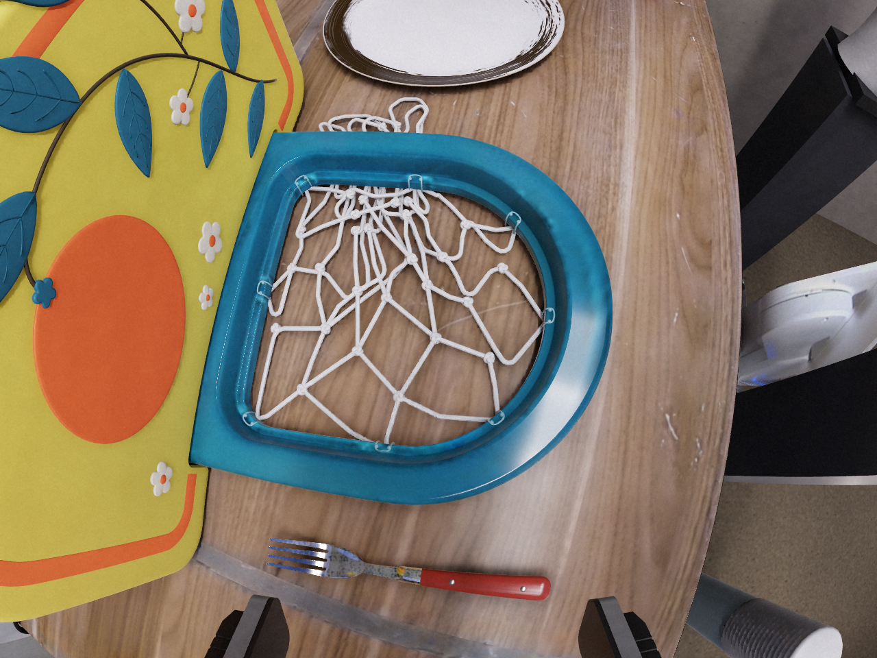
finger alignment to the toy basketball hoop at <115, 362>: Left: 166 mm / up: 44 mm
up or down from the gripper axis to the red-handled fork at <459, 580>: Down
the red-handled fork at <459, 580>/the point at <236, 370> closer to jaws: The red-handled fork
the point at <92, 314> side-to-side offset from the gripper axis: Left: 164 mm
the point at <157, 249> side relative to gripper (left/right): Left
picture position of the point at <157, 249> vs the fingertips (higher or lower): Higher
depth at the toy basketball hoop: 191 mm
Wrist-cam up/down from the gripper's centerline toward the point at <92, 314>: Up
